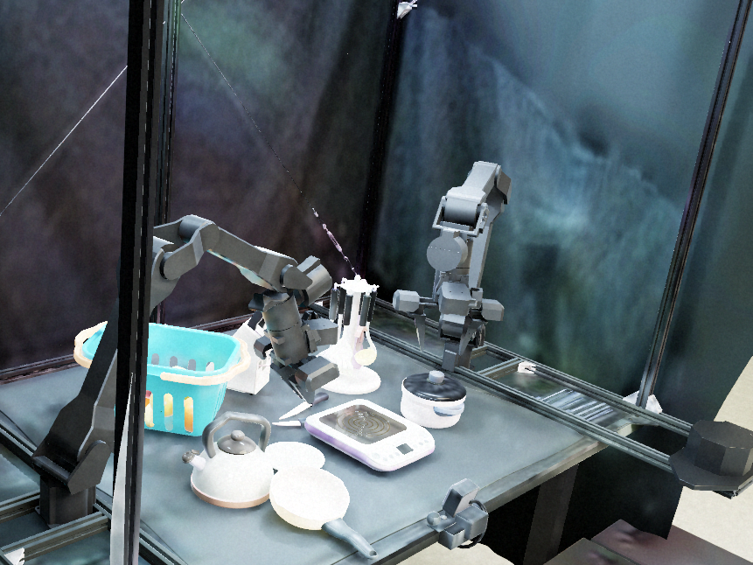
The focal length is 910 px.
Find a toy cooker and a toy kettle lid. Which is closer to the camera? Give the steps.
Toy cooker: pixel (372, 435), depth ≈ 148.4 cm
Toy kettle lid: pixel (242, 443), depth ≈ 131.6 cm
Compare the depths: 131.6 < 148.4
Answer: toy kettle lid
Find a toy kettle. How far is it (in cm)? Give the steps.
Position in the image: (239, 481)
Edges: (224, 412), (230, 508)
Size in pixels = √((230 - 224)² + (508 - 412)²) = 96 px
True size ≈ 13.5 cm
Depth = focal length × true size / size in pixels = 910 × 13.5 / 96 = 128.0 cm
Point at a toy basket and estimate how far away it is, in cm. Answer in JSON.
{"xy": [208, 394], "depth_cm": 143.8}
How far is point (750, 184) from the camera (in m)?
1.589
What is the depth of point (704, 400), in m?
1.721
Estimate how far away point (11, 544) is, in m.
1.137
